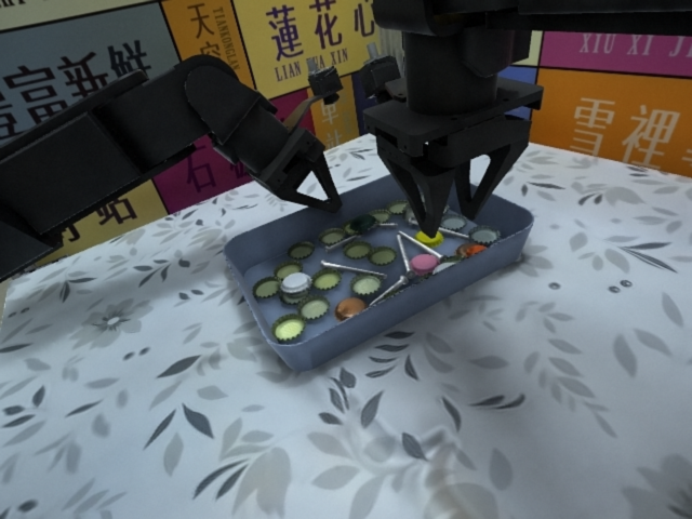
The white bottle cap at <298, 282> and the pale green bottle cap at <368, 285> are 3in apart.
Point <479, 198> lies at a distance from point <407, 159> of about 3in.
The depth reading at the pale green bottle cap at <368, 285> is 15in.
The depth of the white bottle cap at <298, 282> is 15in.
